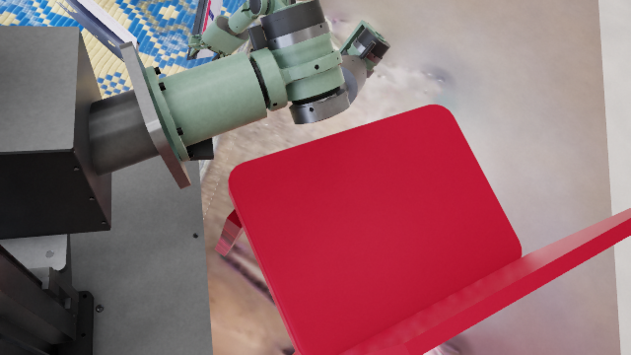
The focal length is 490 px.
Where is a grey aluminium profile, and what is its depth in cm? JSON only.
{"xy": [114, 32], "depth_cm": 141.4}
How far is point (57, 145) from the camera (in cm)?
49.2
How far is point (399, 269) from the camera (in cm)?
82.6
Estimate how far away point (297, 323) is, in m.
0.75
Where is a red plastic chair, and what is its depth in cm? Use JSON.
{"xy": [384, 252], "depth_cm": 83.4}
